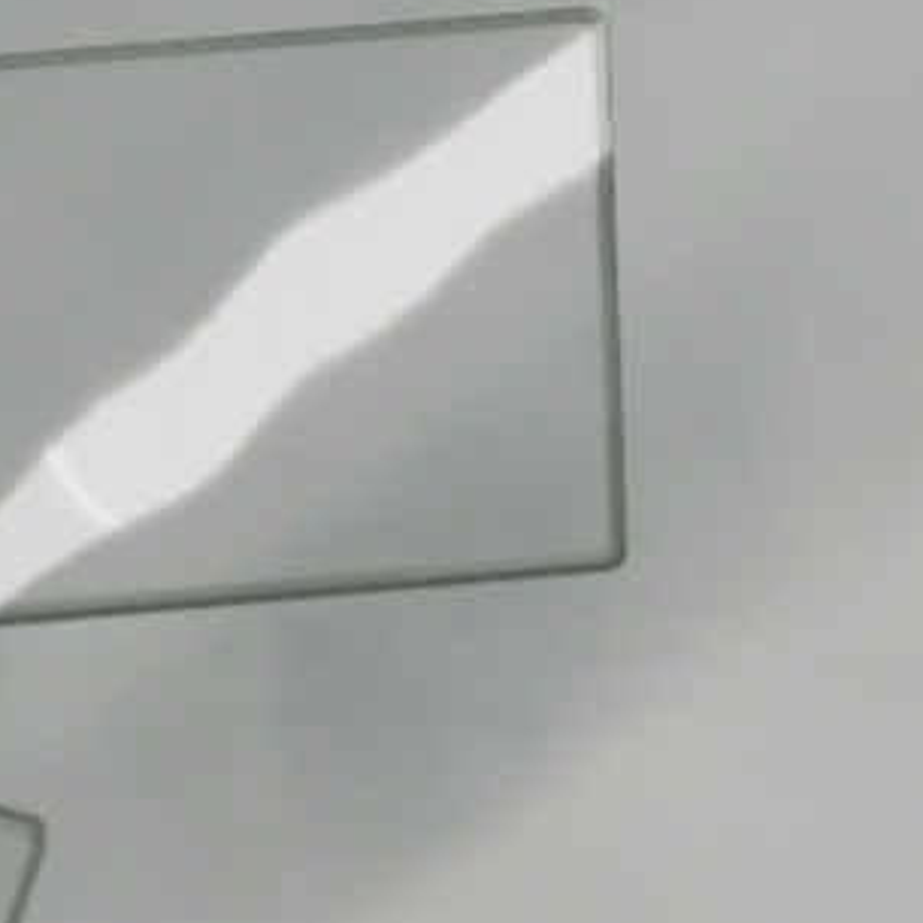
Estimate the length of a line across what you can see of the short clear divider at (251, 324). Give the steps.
True size ~ 4.0 cm
Opposite edges: (228, 33), (274, 602)
Size in the image = sqrt((274 - 228)**2 + (602 - 33)**2) = 571 px
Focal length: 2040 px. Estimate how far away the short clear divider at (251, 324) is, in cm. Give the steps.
Depth = focal length * true size / size in the image = 2040 * 4.0 / 571 = 14.3 cm
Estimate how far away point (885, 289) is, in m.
0.146
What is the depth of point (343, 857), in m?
0.158
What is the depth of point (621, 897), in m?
0.161
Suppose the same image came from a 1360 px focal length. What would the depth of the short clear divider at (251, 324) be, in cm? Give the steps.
Depth = focal length * true size / size in the image = 1360 * 4.0 / 571 = 9.5 cm
